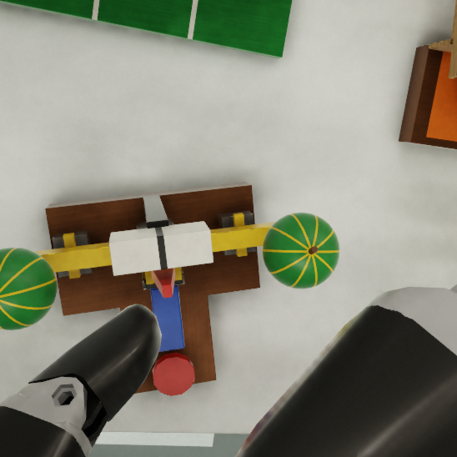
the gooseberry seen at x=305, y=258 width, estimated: 3.9 cm
